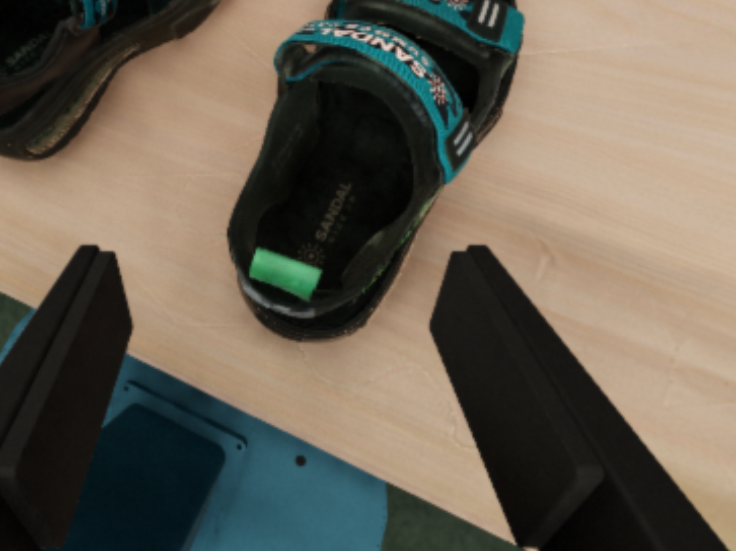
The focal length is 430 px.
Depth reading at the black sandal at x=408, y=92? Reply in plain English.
The camera is 0.123m from the black sandal at x=408, y=92.

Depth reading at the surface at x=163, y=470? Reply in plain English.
The camera is 0.448m from the surface at x=163, y=470.

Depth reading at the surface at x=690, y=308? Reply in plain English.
The camera is 0.226m from the surface at x=690, y=308.

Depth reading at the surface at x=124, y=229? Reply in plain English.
The camera is 0.204m from the surface at x=124, y=229.

